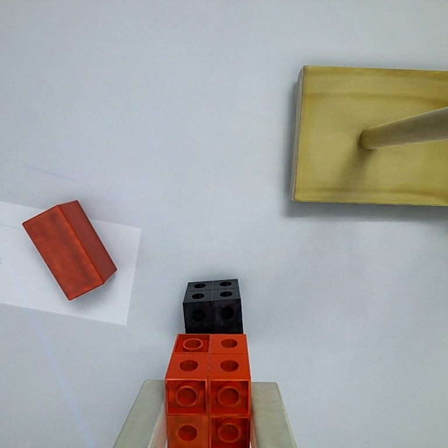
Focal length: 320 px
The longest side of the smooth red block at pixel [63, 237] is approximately 6.0cm.
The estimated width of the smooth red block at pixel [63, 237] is 3.9cm.
